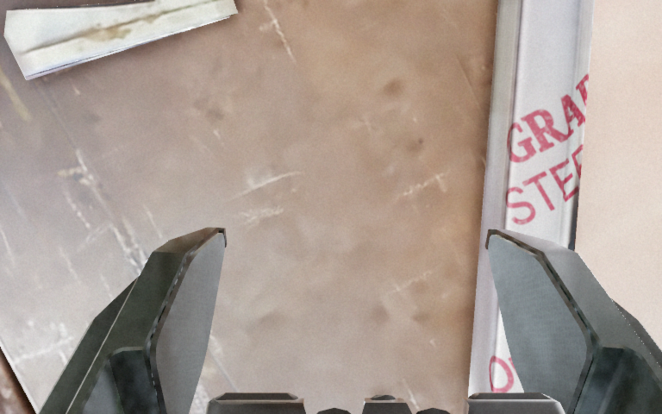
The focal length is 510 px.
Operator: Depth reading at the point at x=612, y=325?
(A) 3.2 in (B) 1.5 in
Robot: (A) 3.2 in
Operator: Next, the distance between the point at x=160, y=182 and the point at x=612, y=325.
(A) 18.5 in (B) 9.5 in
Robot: (B) 9.5 in
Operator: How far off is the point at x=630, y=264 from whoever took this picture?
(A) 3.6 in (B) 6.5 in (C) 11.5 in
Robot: (C) 11.5 in
